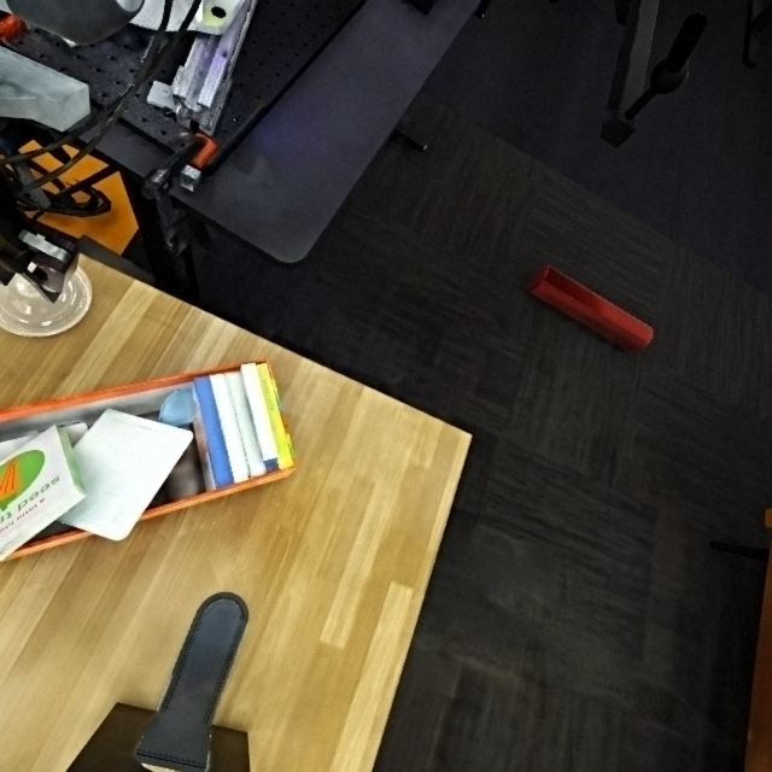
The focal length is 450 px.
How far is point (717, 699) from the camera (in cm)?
139.3
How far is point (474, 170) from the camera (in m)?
1.695
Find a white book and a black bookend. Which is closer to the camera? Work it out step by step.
White book: pixel (124, 477), depth ~ 36.3 cm
Black bookend: pixel (187, 696), depth ~ 41.0 cm
Compare the depths: 36.3 < 41.0
Answer: white book
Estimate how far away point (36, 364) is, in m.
0.448
